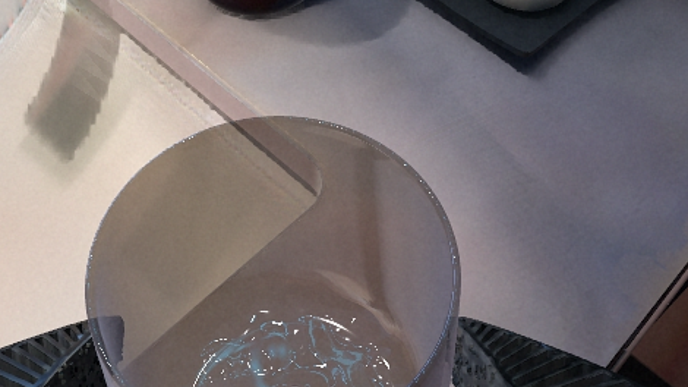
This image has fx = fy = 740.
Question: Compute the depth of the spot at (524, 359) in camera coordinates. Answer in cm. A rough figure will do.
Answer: 15 centimeters.

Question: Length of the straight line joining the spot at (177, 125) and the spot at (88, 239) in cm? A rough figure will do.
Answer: 8 centimeters.

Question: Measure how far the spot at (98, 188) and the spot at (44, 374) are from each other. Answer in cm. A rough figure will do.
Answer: 25 centimeters.

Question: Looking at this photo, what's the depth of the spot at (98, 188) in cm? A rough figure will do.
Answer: 38 centimeters.

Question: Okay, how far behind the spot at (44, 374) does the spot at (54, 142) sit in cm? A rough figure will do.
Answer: 26 centimeters.

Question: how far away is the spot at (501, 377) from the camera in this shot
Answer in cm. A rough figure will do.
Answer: 14 centimeters.

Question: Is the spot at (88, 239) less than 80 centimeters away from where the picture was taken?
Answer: Yes.

